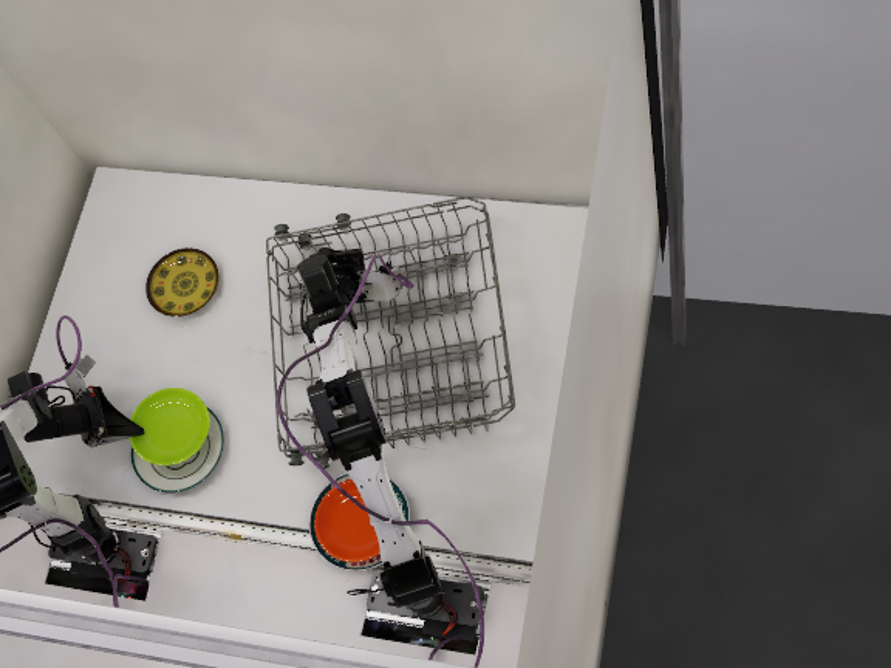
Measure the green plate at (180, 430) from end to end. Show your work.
Real size ≈ 15.0 cm
Edges: (170, 388), (170, 465)
Apparent size = 465 - 388 = 77 px
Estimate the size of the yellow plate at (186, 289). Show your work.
Real size ≈ 15.1 cm
Edges: (154, 309), (208, 255)
Apparent size = √((208 - 154)² + (309 - 255)²) = 76 px
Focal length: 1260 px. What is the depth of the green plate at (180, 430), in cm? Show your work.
Distance from the camera = focal length × real size / apparent size = 1260 × 15.0 / 77 = 245.5 cm
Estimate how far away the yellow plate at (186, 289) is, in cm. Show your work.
Distance from the camera = focal length × real size / apparent size = 1260 × 15.1 / 76 = 250.3 cm
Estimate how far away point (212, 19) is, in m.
2.11
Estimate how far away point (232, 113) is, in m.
2.38
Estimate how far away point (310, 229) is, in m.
2.42
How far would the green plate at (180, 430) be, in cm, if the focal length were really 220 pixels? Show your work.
Distance from the camera = focal length × real size / apparent size = 220 × 15.0 / 77 = 42.9 cm
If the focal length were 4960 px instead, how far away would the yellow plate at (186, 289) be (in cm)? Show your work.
Distance from the camera = focal length × real size / apparent size = 4960 × 15.1 / 76 = 985.5 cm
